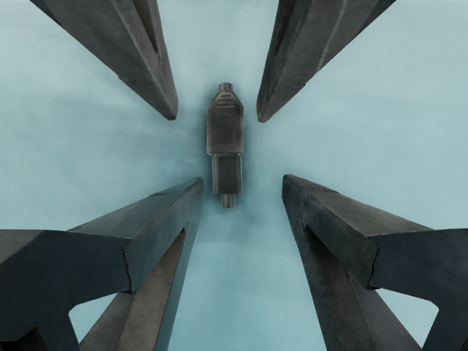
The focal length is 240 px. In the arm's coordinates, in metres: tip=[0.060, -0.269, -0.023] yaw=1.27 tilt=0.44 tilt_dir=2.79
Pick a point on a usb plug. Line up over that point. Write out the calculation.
Usb plug: pixel (226, 166)
Going straight down, the gripper lands at: (239, 194)
Offset right in the picture: about -0.006 m
Offset up in the picture: about 0.014 m
Picture right, in the arm's axes = (cos(yaw), sin(yaw)) = (cos(1.27), sin(1.27)) = (0.296, 0.955)
Picture up, in the arm's axes = (-sin(yaw), cos(yaw)) = (-0.955, 0.296)
Move = offset right * picture right + offset up * picture up = -0.006 * (0.296, 0.955) + 0.014 * (-0.955, 0.296) = (-0.015, -0.002) m
Goal = tip + move = (0.060, -0.269) + (-0.015, -0.002) = (0.045, -0.271) m
Distance to move = sqrt((-0.015)^2 + (-0.002)^2) = 0.015 m
Already lined up (within 0.02 m)? 0.015 < 0.02, so yes
